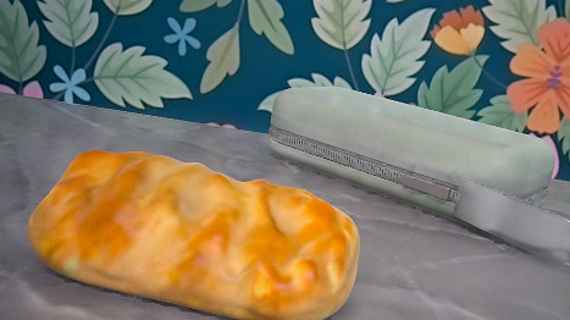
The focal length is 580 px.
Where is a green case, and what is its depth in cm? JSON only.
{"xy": [454, 170], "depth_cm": 29.8}
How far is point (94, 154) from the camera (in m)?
0.21
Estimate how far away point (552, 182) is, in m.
0.42
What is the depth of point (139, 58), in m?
0.46
